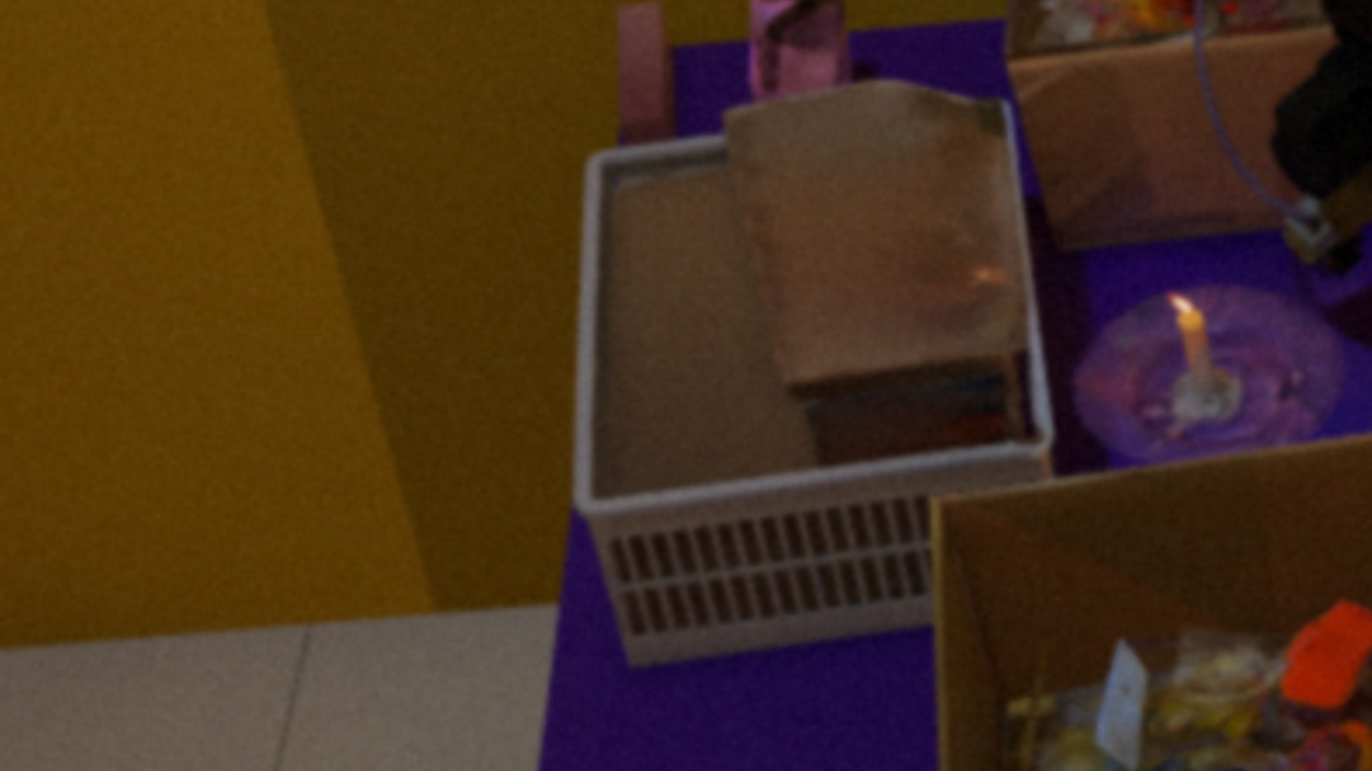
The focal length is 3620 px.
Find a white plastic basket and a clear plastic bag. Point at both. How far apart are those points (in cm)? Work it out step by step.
White plastic basket: pixel (755, 439), depth ≈ 234.7 cm
Clear plastic bag: pixel (1144, 678), depth ≈ 218.5 cm
Difference in the image plane ≈ 28.1 cm
Depth difference = 234.7 − 218.5 = 16.2 cm
Total distance = √(difference in the image plane² + depth difference²) = √(28.1² + 16.2²) = 32.4 cm
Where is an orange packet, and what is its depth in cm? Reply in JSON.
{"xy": [1314, 689], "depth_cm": 217.1}
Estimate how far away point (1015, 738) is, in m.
2.211
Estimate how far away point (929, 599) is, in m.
2.347
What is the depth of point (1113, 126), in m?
2.616
